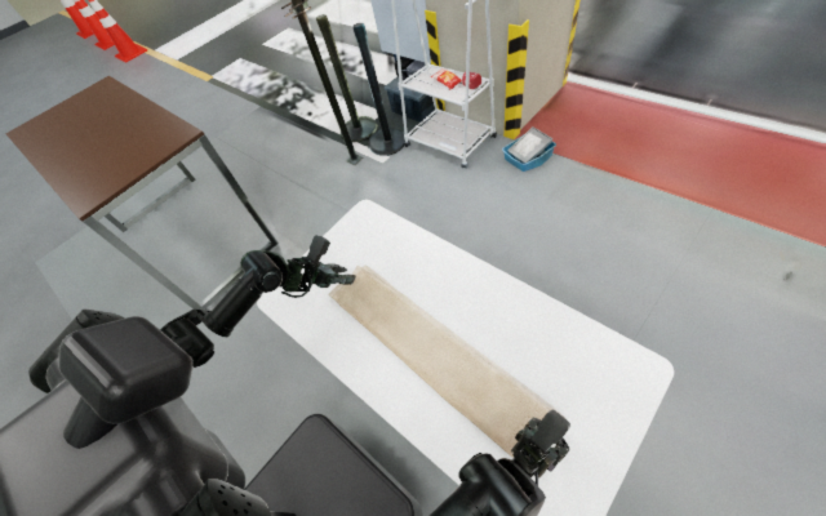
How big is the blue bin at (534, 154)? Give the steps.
Actual span ≈ 30.3 cm
Edge pixels: (512, 163), (549, 136)
Apparent span = √((549 - 512)² + (163 - 136)²) = 46 px
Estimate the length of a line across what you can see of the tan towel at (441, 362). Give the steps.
Actual span ≈ 16.7 cm
Edge pixels: (425, 381), (462, 339)
Apparent span = √((462 - 425)² + (381 - 339)²) = 56 px
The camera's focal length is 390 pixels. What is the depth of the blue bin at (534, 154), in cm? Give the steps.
Distance from the camera = focal length · actual span / apparent span = 390 · 30.3 / 46 = 256.9 cm
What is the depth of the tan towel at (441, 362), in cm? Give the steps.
Distance from the camera = focal length · actual span / apparent span = 390 · 16.7 / 56 = 116.3 cm
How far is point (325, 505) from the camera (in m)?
1.399
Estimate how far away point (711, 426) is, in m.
1.618
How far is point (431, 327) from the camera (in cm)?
121.5
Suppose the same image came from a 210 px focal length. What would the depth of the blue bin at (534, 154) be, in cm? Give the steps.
Distance from the camera = focal length · actual span / apparent span = 210 · 30.3 / 46 = 138.3 cm
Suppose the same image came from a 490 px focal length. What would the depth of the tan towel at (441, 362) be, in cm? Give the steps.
Distance from the camera = focal length · actual span / apparent span = 490 · 16.7 / 56 = 146.1 cm
